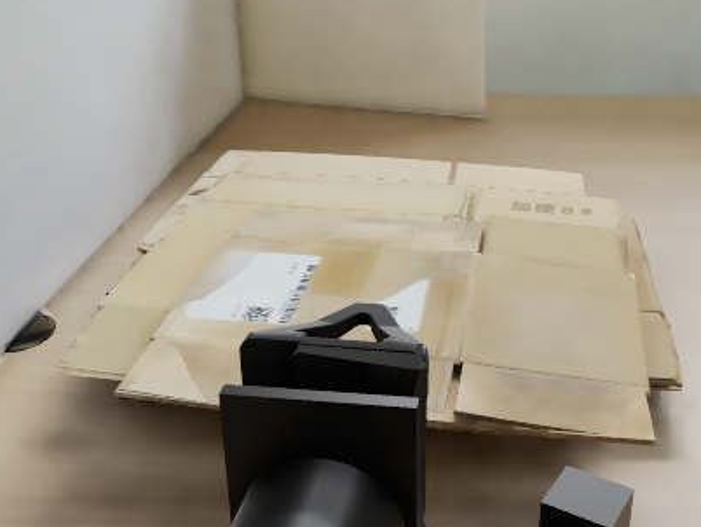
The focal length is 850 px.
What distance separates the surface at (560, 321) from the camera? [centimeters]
46.2
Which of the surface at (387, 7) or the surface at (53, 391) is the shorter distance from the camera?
surface at (53, 391)
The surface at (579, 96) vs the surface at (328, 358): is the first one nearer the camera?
no
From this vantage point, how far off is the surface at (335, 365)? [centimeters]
29.7
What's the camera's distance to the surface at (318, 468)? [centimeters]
28.2
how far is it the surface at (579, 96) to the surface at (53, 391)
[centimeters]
77.8
